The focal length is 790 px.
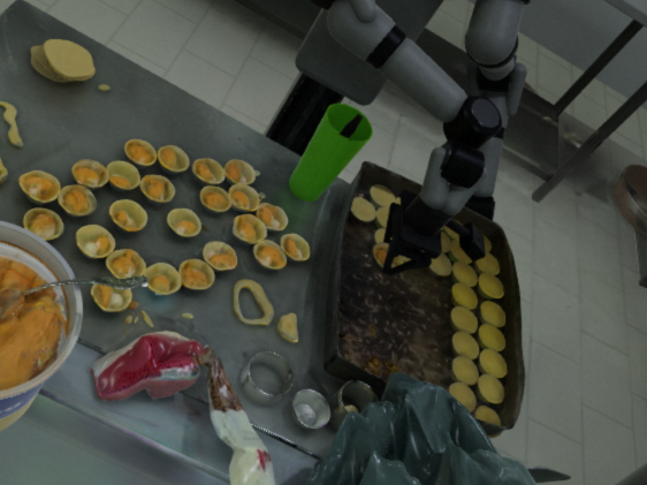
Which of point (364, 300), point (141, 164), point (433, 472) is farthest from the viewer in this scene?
point (364, 300)

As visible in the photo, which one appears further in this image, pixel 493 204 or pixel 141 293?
pixel 493 204

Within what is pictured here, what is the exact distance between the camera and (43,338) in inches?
30.87

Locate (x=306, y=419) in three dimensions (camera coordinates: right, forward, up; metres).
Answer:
(-0.023, 1.073, -0.241)

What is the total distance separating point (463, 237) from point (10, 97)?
0.705 meters

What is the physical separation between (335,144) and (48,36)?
1.669ft

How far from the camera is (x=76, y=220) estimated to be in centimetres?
109.3

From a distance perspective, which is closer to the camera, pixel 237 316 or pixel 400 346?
pixel 237 316

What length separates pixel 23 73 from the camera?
120.9 cm

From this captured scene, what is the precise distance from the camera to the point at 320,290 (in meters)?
1.224

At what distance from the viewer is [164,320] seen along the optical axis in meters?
1.063

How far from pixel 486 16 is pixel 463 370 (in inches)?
22.61

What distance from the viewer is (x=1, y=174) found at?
3.509 feet

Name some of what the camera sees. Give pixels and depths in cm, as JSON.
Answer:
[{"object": "filled shell", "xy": [240, 169], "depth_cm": 128.8}, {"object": "spoon", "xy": [15, 296], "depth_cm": 78.8}]

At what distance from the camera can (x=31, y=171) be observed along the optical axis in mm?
1108

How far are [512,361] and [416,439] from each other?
337 millimetres

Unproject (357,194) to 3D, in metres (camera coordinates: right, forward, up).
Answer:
(0.060, 1.397, 0.086)

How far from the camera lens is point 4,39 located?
1.231m
